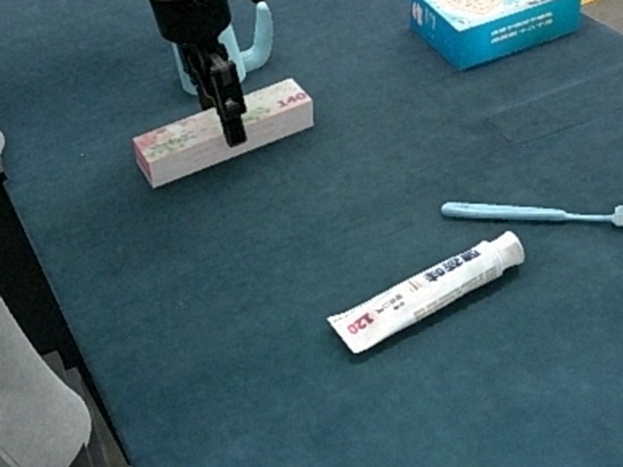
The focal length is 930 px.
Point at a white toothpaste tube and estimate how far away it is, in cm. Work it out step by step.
Position in the image: (357, 323)
Edges: (340, 336), (500, 257)
Span in the image = √((500 - 340)² + (336 - 257)²) = 178 px
True span ≈ 15.6 cm
Depth = focal length × true span / span in the image = 930 × 15.6 / 178 = 81.5 cm
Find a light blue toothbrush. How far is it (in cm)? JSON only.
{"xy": [477, 211], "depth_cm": 89.1}
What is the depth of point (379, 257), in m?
0.877
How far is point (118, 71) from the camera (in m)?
1.199
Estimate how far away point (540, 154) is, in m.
0.955
